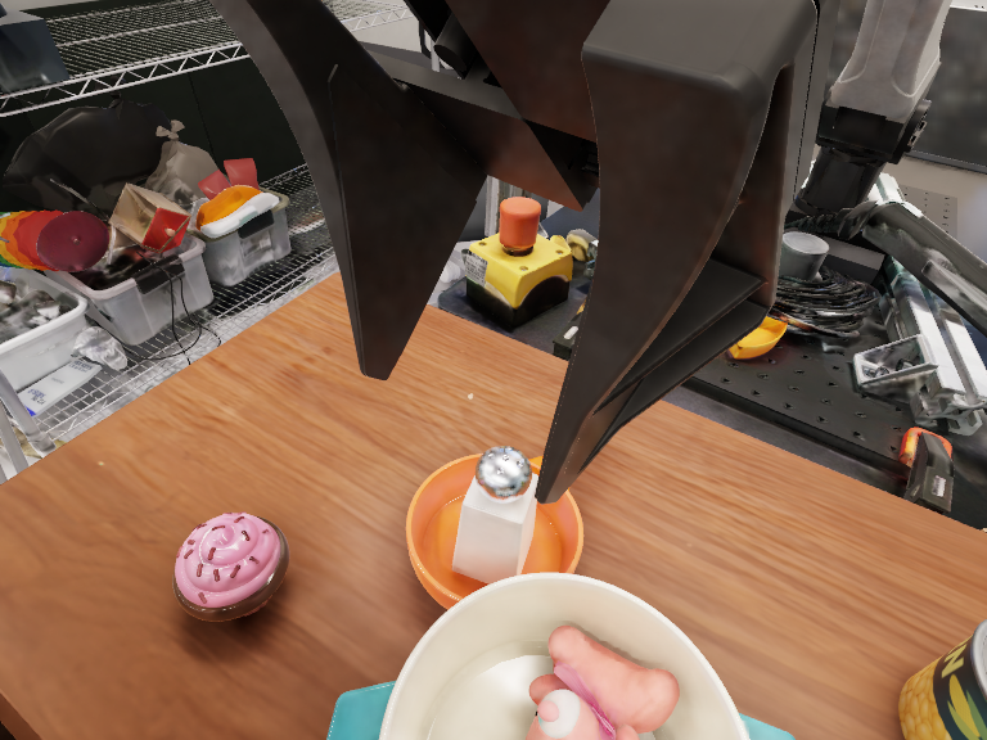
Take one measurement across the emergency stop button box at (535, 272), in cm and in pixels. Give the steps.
Actual span ≈ 10.0 cm
Edge pixels: (486, 237), (567, 296)
Span in pixels = √((567 - 486)² + (296 - 237)²) = 100 px
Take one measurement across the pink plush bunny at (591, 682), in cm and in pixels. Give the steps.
Actual span ≈ 5.9 cm
Edge pixels: (531, 682), (678, 682)
Span in pixels = 678 - 531 = 147 px
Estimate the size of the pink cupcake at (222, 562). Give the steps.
Actual span ≈ 4.7 cm
Edge pixels: (188, 537), (271, 597)
Span in pixels = √((271 - 188)² + (597 - 537)²) = 102 px
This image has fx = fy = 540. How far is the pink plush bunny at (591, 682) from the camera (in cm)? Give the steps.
Distance = focal length × actual span / span in pixels = 540 × 5.9 / 147 = 21.7 cm
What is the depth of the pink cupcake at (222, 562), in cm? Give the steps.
Distance = focal length × actual span / span in pixels = 540 × 4.7 / 102 = 24.9 cm
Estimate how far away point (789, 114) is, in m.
0.065
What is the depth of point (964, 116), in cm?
83.9
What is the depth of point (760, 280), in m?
0.120
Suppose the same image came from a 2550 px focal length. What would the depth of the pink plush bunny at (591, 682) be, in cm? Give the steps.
Distance = focal length × actual span / span in pixels = 2550 × 5.9 / 147 = 102.3 cm
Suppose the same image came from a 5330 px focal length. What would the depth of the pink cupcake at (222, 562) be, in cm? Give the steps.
Distance = focal length × actual span / span in pixels = 5330 × 4.7 / 102 = 245.6 cm
